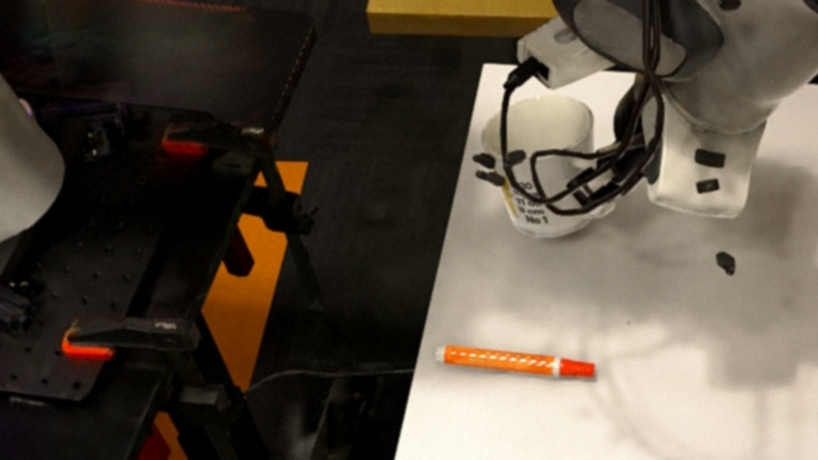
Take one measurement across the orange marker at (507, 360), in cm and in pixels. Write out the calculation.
True size ~ 10.3 cm
Opposite edges: (436, 353), (560, 366)
Apparent size = sqrt((560 - 436)**2 + (366 - 353)**2) = 125 px
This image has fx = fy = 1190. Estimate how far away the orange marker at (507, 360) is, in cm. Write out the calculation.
Depth = focal length * true size / apparent size = 1190 * 10.3 / 125 = 98.1 cm
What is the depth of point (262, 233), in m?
2.024
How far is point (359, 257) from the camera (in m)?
1.988
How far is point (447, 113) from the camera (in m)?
2.168
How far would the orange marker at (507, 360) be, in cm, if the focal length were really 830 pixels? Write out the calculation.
Depth = focal length * true size / apparent size = 830 * 10.3 / 125 = 68.4 cm
